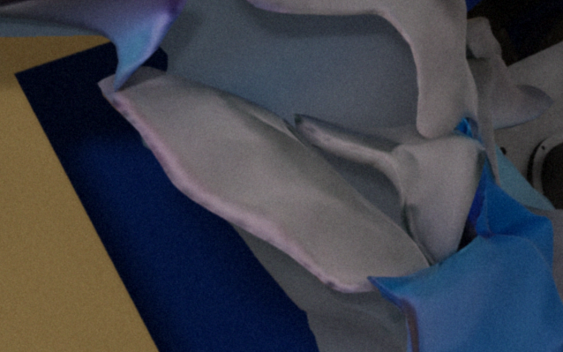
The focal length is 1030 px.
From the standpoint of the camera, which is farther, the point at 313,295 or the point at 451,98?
the point at 451,98

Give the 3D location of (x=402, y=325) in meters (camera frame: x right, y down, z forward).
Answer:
(0.087, 0.108, 0.738)

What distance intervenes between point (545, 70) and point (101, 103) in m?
0.89

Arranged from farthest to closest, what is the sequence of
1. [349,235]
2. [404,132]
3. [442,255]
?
[404,132]
[442,255]
[349,235]

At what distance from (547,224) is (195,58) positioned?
39.1cm

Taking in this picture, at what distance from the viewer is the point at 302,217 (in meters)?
0.69

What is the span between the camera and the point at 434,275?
2.432ft

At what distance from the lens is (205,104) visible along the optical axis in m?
0.73

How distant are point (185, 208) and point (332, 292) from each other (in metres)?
0.32

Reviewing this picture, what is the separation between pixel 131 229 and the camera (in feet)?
3.14

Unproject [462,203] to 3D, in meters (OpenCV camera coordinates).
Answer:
(0.144, 0.022, 0.814)

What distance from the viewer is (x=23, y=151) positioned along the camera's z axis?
0.78m

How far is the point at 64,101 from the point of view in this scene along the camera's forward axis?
38.08 inches

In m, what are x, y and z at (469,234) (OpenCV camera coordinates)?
(0.152, 0.047, 0.830)

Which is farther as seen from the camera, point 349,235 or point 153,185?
point 153,185

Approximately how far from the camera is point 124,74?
70.6 centimetres

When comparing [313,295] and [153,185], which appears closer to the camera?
[313,295]

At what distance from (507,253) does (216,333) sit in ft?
0.92

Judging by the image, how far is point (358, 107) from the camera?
831 mm

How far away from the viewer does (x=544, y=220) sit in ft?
3.16

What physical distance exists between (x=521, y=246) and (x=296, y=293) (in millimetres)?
249

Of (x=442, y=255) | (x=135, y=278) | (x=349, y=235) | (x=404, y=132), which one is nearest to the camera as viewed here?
(x=349, y=235)

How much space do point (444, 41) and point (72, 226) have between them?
33.7cm
